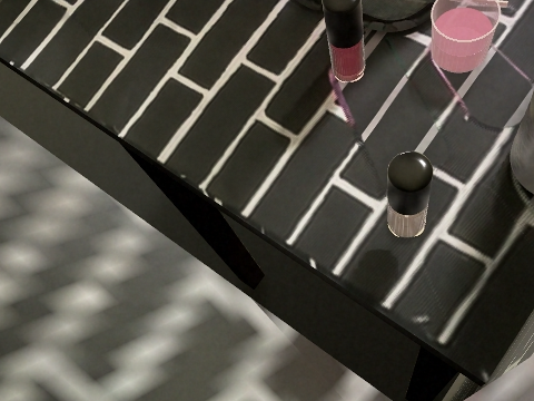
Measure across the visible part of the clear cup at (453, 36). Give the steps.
True size ≈ 4.0 cm
Opposite edges: (431, 36), (492, 36)
Apparent size = 492 - 431 = 61 px
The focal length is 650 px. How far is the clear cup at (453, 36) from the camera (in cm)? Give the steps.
Distance = focal length · true size / apparent size = 650 · 4.0 / 61 = 42.6 cm
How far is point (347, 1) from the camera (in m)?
0.415
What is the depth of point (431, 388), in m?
0.730
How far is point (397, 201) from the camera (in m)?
0.383
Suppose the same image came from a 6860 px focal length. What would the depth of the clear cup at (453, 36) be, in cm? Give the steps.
Distance = focal length · true size / apparent size = 6860 · 4.0 / 61 = 449.8 cm
